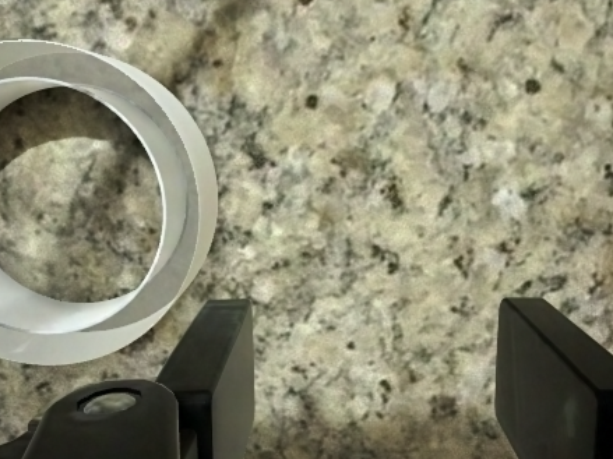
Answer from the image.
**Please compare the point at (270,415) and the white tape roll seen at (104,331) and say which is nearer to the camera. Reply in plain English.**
In the depth comparison of the point at (270,415) and the white tape roll seen at (104,331), the closer one is the white tape roll seen at (104,331).

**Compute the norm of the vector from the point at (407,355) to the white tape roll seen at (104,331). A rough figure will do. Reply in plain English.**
The distance separating the point at (407,355) and the white tape roll seen at (104,331) is roughly 11 cm.

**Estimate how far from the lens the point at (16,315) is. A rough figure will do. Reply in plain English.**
The range from the camera to the point at (16,315) is 20 cm.

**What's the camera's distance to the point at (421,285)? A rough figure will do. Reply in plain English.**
The camera sees the point at (421,285) at a depth of 21 cm.

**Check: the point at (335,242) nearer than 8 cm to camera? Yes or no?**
No.

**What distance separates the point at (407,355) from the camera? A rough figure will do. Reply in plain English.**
The point at (407,355) is at a depth of 22 cm.

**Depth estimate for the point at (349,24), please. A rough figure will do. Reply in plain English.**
The distance from the camera to the point at (349,24) is 20 cm.

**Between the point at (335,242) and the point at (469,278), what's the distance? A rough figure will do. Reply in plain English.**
The distance separating the point at (335,242) and the point at (469,278) is roughly 5 cm.

